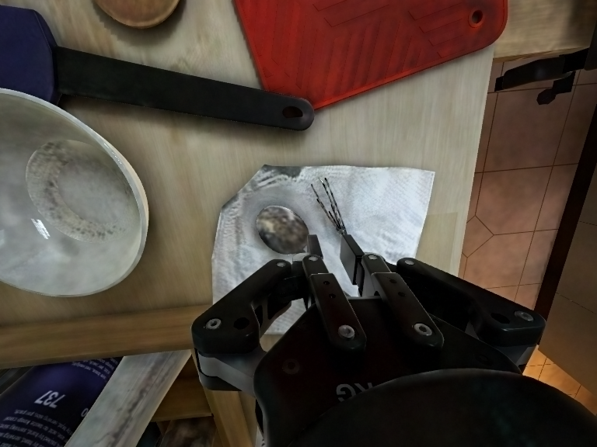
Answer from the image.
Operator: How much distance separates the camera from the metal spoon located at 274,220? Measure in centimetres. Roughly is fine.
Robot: 20 cm
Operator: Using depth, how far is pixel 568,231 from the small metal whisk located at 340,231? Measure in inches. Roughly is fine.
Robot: 69 in
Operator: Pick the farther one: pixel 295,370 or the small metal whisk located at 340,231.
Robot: the small metal whisk located at 340,231
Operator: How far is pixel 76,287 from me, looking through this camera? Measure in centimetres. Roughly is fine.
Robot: 18 cm
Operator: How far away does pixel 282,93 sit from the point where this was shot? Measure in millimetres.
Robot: 177 mm
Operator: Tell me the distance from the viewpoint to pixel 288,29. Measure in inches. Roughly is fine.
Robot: 6 in
